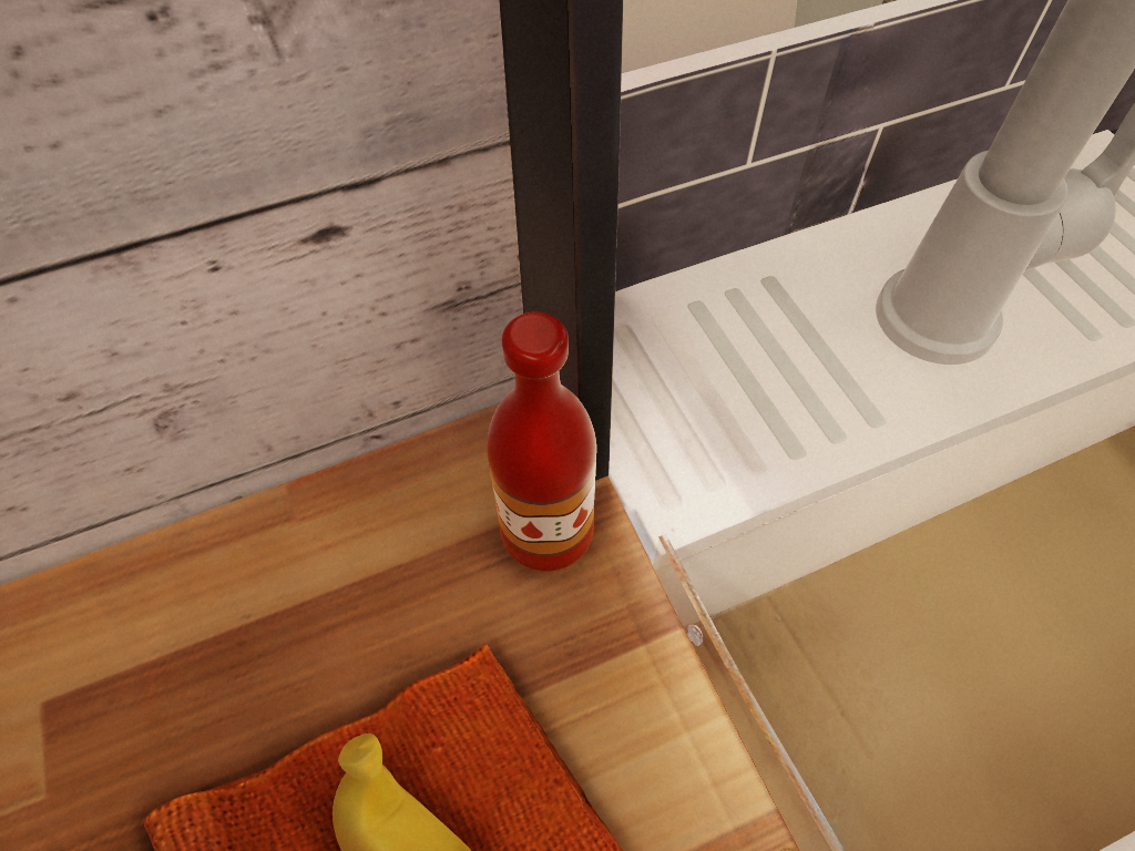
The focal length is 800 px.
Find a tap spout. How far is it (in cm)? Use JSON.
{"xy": [1041, 157], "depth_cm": 25.4}
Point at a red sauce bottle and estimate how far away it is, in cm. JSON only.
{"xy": [535, 460], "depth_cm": 21.6}
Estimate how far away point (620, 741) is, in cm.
24.6
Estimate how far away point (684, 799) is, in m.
0.237
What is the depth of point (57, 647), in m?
0.263
